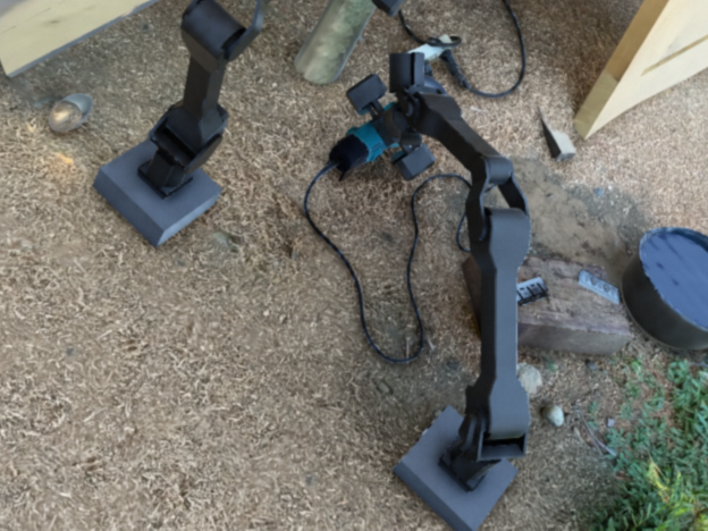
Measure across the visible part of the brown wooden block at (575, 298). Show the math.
Physical size ≈ 16.0 cm
Opposite edges: (571, 352), (578, 262)
Apparent size = √((578 − 571)² + (352 − 262)²) = 90 px
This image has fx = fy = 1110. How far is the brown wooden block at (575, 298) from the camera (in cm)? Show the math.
Depth = focal length × physical size ÷ apparent size = 1110 × 16.0 ÷ 90 = 197.3 cm
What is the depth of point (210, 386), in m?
1.57
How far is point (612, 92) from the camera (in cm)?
210.4
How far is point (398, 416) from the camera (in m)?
1.66
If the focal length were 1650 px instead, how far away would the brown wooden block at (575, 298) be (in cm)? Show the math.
Depth = focal length × physical size ÷ apparent size = 1650 × 16.0 ÷ 90 = 293.3 cm
